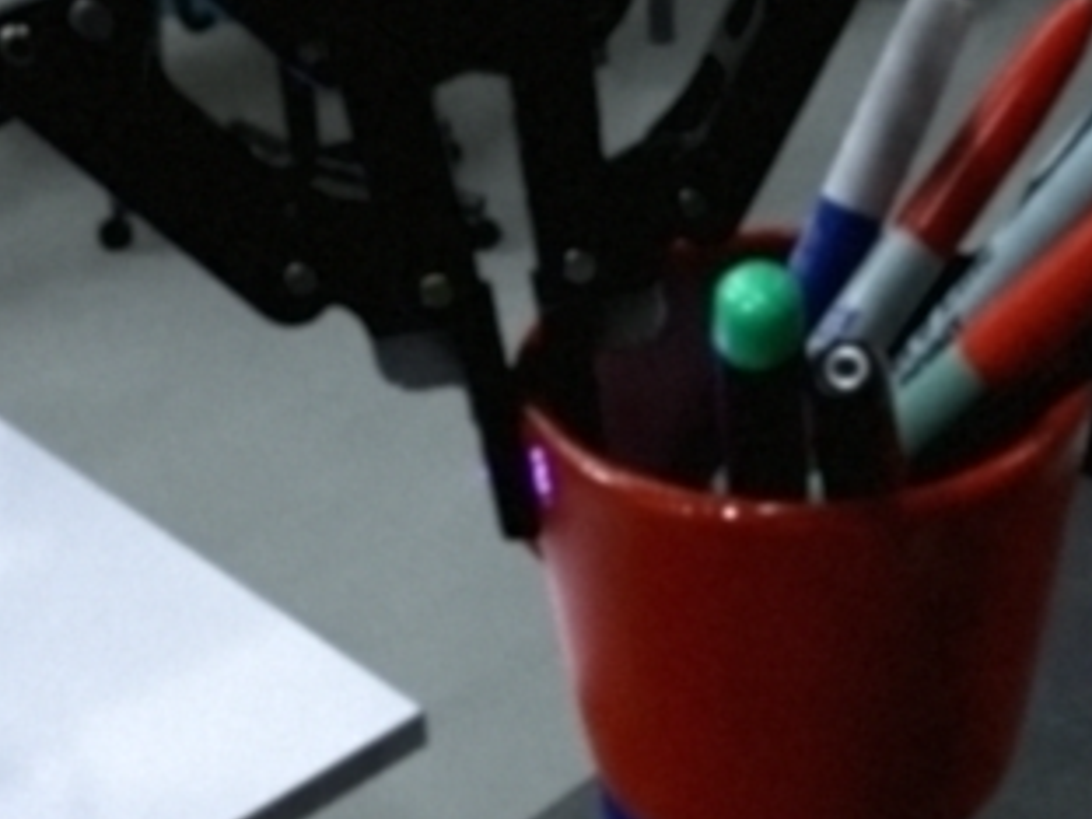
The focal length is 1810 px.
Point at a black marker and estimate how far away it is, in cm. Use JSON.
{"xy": [855, 407], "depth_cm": 22.9}
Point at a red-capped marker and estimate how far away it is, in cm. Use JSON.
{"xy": [999, 131], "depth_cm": 31.1}
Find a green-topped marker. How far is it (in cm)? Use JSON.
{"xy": [771, 407], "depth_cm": 23.5}
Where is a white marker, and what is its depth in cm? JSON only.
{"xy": [880, 152], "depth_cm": 31.0}
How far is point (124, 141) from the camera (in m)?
0.246
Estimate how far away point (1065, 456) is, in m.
0.272
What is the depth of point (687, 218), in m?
0.267
